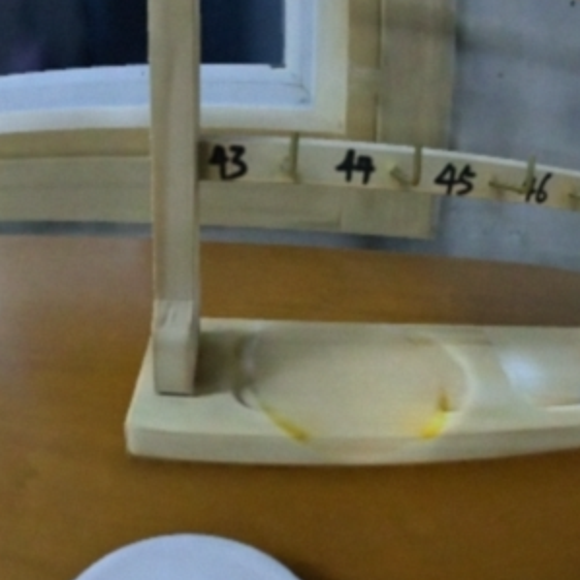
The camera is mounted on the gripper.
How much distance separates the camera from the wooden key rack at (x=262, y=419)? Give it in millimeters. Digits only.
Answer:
177
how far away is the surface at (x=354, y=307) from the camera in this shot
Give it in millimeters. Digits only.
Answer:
304
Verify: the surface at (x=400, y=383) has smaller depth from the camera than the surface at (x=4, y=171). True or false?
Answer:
true
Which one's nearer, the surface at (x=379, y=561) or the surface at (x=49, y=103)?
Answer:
surface at (x=379, y=561)
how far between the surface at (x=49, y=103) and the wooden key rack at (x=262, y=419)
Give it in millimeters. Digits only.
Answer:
523
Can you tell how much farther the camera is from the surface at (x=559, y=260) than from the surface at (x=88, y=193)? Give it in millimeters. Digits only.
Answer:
57
